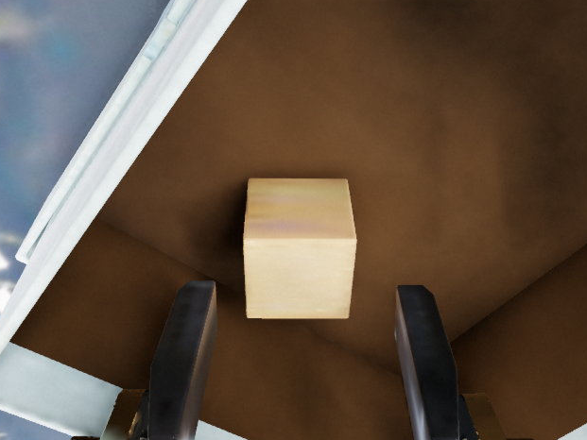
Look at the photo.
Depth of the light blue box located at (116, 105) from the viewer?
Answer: The camera depth at the light blue box located at (116, 105) is 5.2 inches.
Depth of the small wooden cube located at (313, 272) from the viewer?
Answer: The camera depth at the small wooden cube located at (313, 272) is 6.2 inches.
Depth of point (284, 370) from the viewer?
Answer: The camera depth at point (284, 370) is 7.5 inches.
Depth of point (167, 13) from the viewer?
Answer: The camera depth at point (167, 13) is 4.9 inches.
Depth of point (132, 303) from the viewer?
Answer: The camera depth at point (132, 303) is 6.7 inches.
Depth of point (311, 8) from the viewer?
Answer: The camera depth at point (311, 8) is 5.7 inches.
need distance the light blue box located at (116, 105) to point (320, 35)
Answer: A straight line from the light blue box located at (116, 105) to point (320, 35) would be 2.1 inches long.
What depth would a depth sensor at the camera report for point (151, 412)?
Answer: The distance between the lens and point (151, 412) is 4.4 inches.
